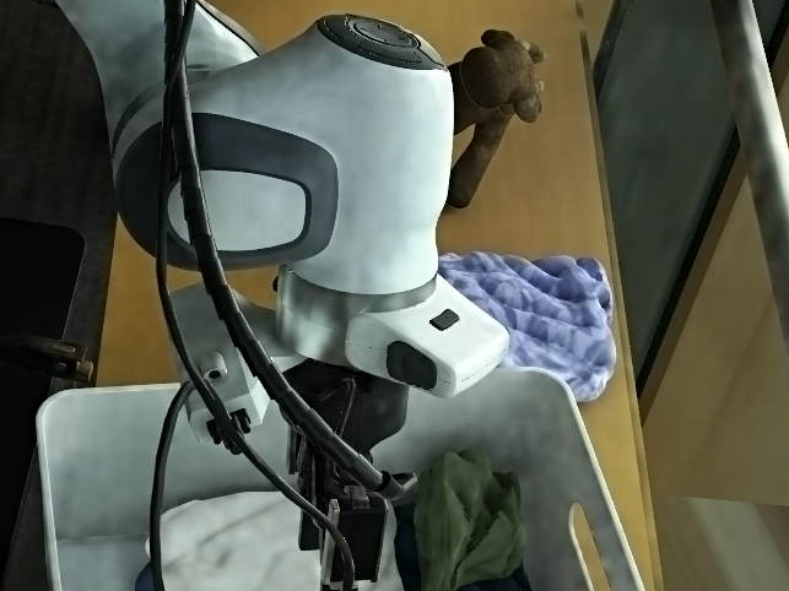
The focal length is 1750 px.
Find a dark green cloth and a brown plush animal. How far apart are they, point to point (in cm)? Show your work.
Dark green cloth: at (475, 513), depth ≈ 125.6 cm
Brown plush animal: at (486, 106), depth ≈ 147.0 cm
Offset across the image ≈ 33.4 cm
Depth offset = 147.0 − 125.6 = 21.4 cm
Straight-line distance = √(offset across the image² + depth offset²) = √(33.4² + 21.4²) = 39.7 cm
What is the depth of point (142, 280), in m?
1.488
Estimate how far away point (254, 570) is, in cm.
123.3
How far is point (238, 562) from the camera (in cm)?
123.4
